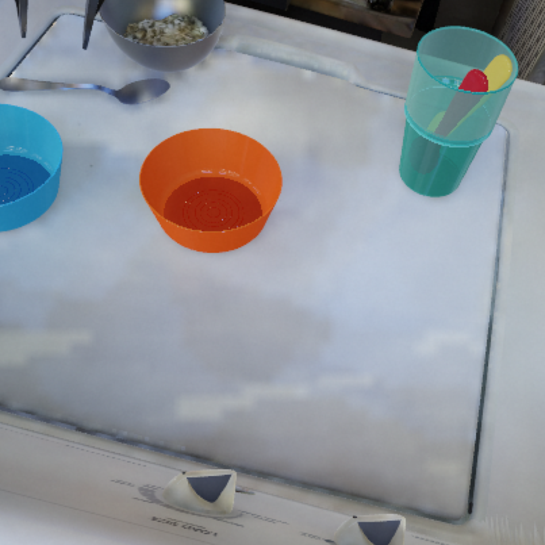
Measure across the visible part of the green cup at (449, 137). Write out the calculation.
True span ~ 15.5 cm
Endpoints: (436, 197), (474, 29)
Span in the image = sqrt((474 - 436)**2 + (197 - 29)**2) = 172 px
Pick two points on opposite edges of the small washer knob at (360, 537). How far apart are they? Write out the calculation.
True span ~ 3.7 cm
Endpoints: (334, 537), (404, 537)
Span in the image = 404 - 334 = 70 px
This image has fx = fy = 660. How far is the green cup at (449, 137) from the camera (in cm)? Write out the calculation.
Distance from the camera = focal length * true span / span in the image = 660 * 15.5 / 172 = 59.5 cm
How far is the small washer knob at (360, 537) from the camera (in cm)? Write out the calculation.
Distance from the camera = focal length * true span / span in the image = 660 * 3.7 / 70 = 34.9 cm
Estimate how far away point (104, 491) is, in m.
0.327
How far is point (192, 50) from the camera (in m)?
0.636
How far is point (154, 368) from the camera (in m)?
0.502
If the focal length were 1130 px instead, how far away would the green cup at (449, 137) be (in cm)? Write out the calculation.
Distance from the camera = focal length * true span / span in the image = 1130 * 15.5 / 172 = 101.8 cm
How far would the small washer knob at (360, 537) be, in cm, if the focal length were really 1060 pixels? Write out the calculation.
Distance from the camera = focal length * true span / span in the image = 1060 * 3.7 / 70 = 56.0 cm
